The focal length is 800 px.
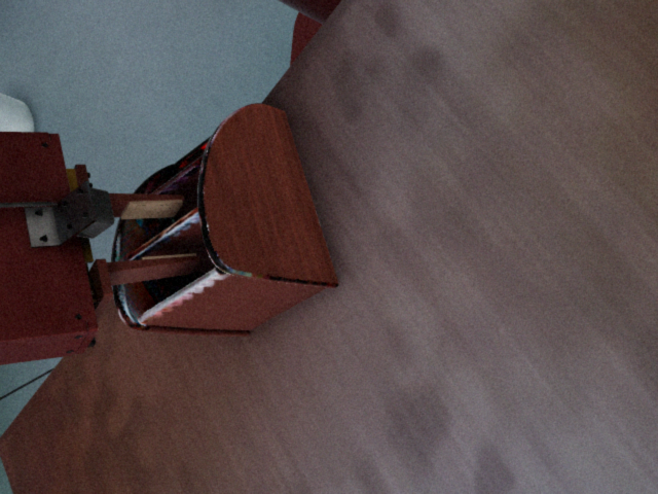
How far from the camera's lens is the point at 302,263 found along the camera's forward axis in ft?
1.865

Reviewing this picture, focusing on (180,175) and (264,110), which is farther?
(264,110)

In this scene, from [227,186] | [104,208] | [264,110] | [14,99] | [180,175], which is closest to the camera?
[104,208]

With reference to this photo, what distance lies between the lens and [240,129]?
0.584 m

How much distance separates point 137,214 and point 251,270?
10.1cm

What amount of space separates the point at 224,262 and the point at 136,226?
123mm

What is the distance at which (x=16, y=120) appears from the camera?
219.3cm

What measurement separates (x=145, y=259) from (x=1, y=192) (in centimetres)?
9.8

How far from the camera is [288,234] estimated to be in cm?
57.1

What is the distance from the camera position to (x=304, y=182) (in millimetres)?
620

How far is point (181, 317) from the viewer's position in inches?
22.26

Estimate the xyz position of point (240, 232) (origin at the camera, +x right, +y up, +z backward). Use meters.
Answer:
(-0.059, 0.010, -0.530)

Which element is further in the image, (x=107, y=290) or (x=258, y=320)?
(x=258, y=320)

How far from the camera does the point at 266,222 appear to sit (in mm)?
557

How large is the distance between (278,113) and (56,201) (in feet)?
0.649

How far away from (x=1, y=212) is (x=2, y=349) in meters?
0.084

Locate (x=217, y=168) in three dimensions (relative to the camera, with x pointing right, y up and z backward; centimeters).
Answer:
(-7.5, 5.3, -54.2)

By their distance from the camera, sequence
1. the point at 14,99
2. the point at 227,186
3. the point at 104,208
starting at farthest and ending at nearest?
1. the point at 14,99
2. the point at 227,186
3. the point at 104,208

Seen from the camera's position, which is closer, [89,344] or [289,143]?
[89,344]

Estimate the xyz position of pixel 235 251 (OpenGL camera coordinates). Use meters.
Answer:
(-0.060, -0.003, -0.517)

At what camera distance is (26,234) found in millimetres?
491

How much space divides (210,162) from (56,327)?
0.485 ft

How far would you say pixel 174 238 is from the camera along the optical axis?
557mm
